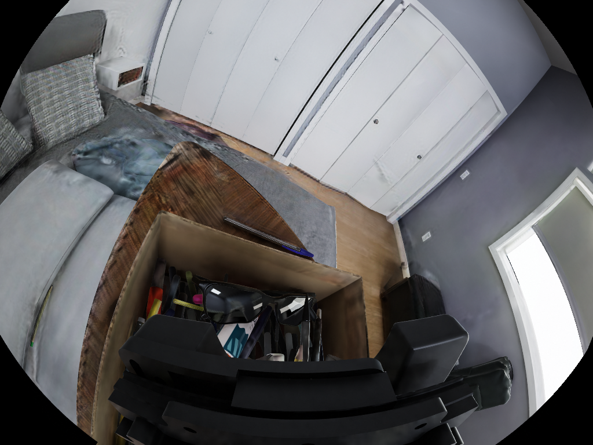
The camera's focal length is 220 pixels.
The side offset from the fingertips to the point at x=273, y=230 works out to 3.9 cm to the left.
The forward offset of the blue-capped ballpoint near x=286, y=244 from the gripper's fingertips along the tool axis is 19.5 cm.
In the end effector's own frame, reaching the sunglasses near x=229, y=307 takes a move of 5.7 cm to the left, 2.1 cm up and 3.3 cm forward.
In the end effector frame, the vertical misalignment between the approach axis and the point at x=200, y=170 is 13.2 cm up.
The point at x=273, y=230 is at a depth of 33.6 cm.
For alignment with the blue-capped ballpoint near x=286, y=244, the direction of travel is left.
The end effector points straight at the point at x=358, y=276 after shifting 6.1 cm to the right and 2.3 cm up.
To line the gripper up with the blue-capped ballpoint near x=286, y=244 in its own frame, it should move 1.9 cm to the left and 1.8 cm up.
